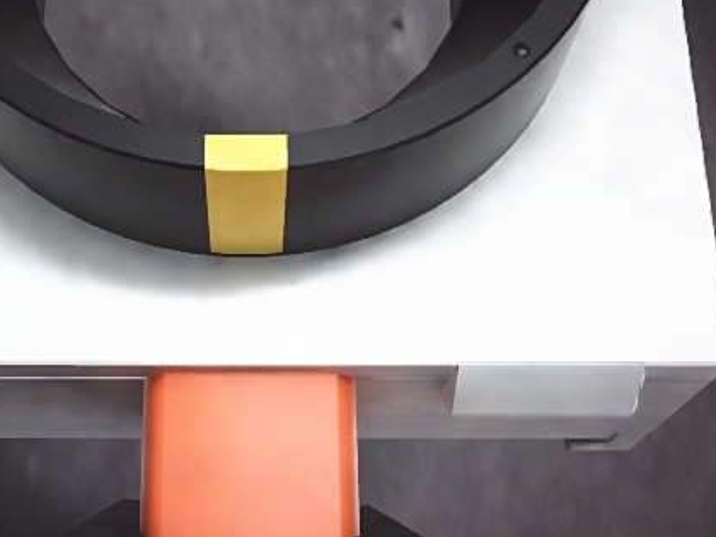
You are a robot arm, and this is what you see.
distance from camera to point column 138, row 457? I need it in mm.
206 millimetres.
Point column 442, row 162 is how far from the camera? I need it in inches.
4.0 inches.
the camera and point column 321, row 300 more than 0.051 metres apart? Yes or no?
Yes.
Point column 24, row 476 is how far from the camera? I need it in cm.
18.9 centimetres.
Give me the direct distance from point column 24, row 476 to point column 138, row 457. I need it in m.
0.022 metres.
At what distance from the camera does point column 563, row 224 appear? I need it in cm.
11.3 centimetres.
